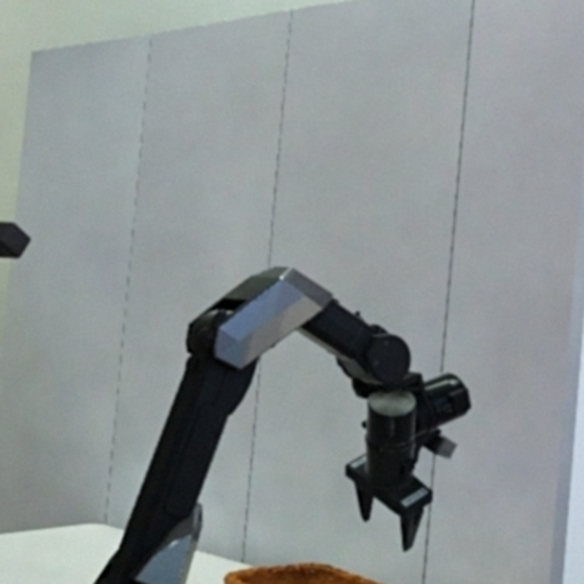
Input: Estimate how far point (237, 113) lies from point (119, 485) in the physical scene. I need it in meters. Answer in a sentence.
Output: It's about 0.81 m.
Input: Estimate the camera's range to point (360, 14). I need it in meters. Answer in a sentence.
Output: The depth is 1.86 m.
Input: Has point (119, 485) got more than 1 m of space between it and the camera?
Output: Yes
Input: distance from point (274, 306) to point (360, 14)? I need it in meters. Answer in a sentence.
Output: I'd say 0.94 m.
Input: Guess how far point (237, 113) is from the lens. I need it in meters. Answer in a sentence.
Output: That's 2.05 m.
